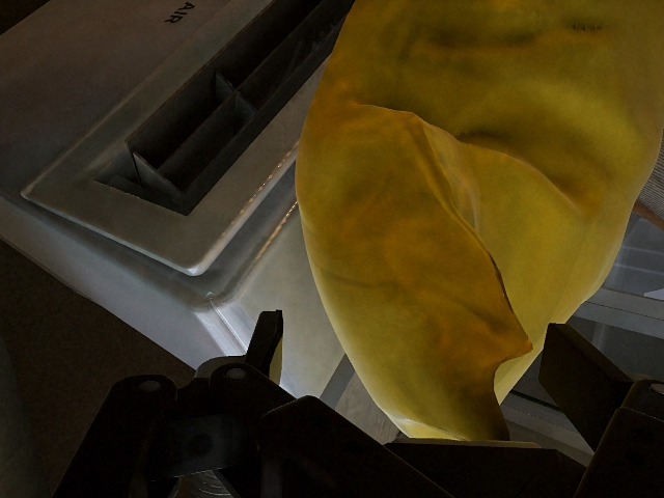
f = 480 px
Measured from the camera, the point at <507, 469> is 4 inches away.
Measured from the camera, the point at <553, 396> is 6 inches away.
Measured from the camera, the point at <37, 339> is 39 inches away.
Measured from the camera, the point at <426, 184> is 6 inches away.
Measured from the camera, the point at <394, 496> is 3 inches away.
Measured from the camera, the point at <200, 395> is 4 inches away.
